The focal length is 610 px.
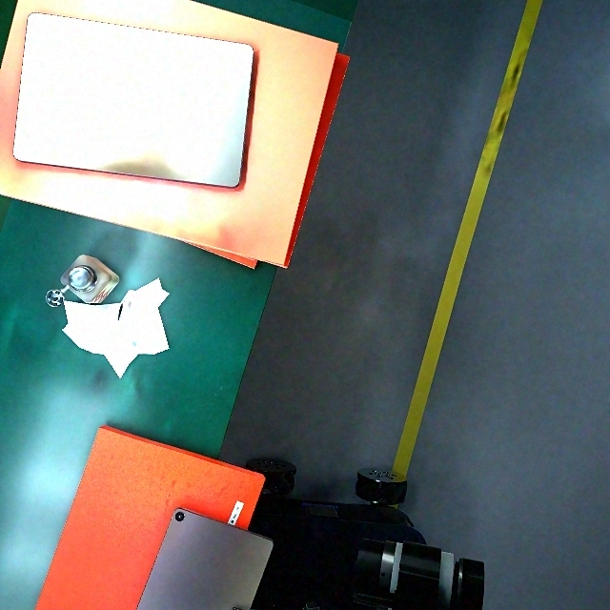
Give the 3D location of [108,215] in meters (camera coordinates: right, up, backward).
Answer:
(-0.224, 0.102, -0.700)

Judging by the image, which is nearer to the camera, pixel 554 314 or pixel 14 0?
pixel 14 0

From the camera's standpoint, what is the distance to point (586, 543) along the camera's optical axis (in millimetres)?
1860

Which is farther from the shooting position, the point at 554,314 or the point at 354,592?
the point at 554,314

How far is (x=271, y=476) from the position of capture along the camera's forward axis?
5.434 feet

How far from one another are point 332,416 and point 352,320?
0.934ft

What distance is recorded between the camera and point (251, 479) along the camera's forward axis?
0.99 m

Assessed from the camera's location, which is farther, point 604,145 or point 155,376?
point 604,145

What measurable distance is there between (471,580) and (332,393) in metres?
1.09

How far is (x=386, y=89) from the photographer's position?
1786mm

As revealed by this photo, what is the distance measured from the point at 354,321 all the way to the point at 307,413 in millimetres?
297

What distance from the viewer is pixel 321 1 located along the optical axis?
1013 millimetres

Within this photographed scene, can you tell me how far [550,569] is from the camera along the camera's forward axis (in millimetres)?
1850

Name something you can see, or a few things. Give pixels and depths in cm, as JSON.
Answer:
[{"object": "alcohol pump bottle", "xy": [105, 282], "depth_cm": 90.9}, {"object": "tablet computer", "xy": [229, 563], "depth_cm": 96.0}, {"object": "white cloth", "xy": [142, 318], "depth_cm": 98.5}]

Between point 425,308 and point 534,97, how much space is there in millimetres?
709

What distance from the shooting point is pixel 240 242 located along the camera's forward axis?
0.71 metres

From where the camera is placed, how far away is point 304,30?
39.78 inches

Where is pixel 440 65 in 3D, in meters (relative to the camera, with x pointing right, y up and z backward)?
(0.398, 0.703, -1.802)
